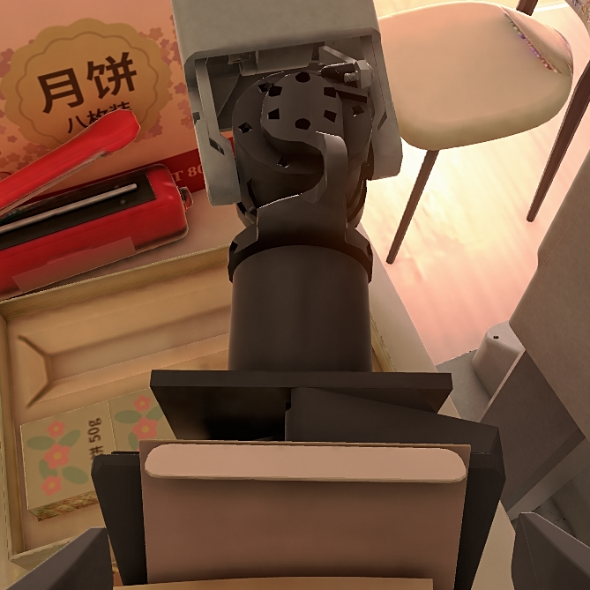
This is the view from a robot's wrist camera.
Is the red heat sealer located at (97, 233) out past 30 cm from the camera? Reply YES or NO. YES
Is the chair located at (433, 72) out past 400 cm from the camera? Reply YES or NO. NO
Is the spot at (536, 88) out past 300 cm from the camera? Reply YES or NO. NO
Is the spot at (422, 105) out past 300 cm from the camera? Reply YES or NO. NO
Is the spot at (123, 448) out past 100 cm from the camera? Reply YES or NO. NO
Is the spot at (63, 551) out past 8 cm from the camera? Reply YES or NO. YES
